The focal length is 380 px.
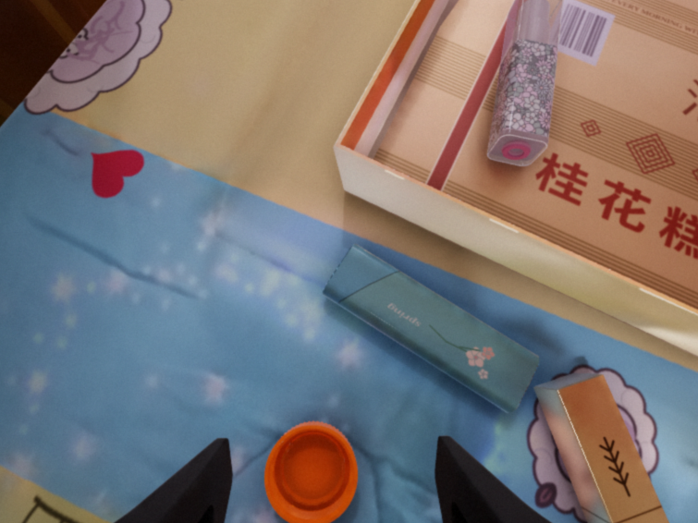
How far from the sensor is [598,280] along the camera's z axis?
0.131 m

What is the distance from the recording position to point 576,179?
167 millimetres

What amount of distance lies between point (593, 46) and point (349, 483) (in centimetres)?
22.2

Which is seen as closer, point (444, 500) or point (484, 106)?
point (444, 500)

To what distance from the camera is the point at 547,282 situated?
0.153 m

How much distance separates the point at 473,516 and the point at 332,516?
0.067m

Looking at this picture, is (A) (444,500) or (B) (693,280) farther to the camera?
(B) (693,280)

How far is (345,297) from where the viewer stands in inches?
5.65

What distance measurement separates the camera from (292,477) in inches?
5.35

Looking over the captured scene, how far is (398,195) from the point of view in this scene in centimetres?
14.4

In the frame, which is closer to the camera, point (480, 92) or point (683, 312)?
point (683, 312)

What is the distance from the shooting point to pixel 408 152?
0.168 m

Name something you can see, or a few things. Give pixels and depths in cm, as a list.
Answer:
- teal rectangular case (363, 285): 14.5 cm
- gold lipstick (628, 499): 12.3 cm
- orange bottle cap (303, 492): 13.5 cm
- floral lip balm tube (528, 84): 15.6 cm

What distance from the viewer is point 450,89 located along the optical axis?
177 mm

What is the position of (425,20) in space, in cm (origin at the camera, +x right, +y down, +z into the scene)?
(3.4, -10.6, 16.8)

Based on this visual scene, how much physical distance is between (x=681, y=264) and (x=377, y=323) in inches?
5.11

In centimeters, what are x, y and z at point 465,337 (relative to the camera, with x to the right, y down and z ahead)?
(4.3, 2.8, 14.1)

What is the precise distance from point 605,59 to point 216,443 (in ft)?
0.751
